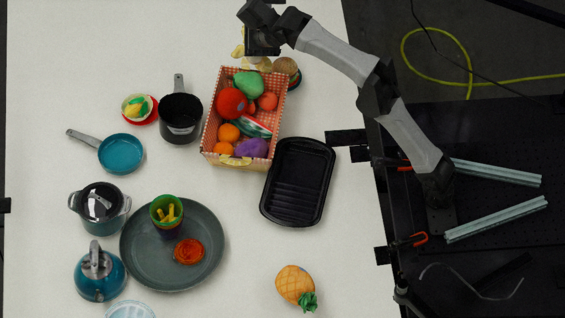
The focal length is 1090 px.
| camera range to the red plush toy at (x=231, y=107) | 9 ft |
| depth reading for the teal kettle at (x=107, y=289) | 8 ft |
| camera depth of the black pot without lid at (x=176, y=123) | 9 ft |
| the surface at (x=137, y=205) camera distance | 9 ft |
| the small blue frying pan at (x=121, y=151) distance from lens | 9 ft |
| depth reading for the black roasting tray at (x=310, y=164) | 9 ft |
| camera range to the surface at (x=360, y=152) | 9 ft |
